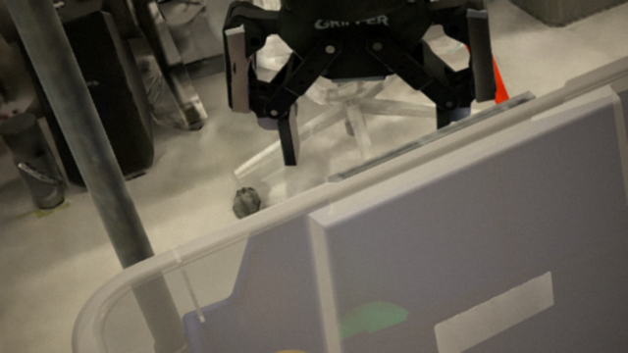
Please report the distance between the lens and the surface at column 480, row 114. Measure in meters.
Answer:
approximately 0.42 metres
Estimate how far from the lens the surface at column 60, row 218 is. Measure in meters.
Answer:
approximately 2.11 metres
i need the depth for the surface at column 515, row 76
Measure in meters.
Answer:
approximately 2.22 metres
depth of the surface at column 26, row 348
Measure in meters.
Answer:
approximately 1.77 metres
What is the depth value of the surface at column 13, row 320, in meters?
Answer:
approximately 1.85 metres
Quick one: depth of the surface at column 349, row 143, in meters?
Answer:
approximately 2.12 metres
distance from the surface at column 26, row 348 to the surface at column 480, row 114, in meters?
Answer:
approximately 1.55 metres
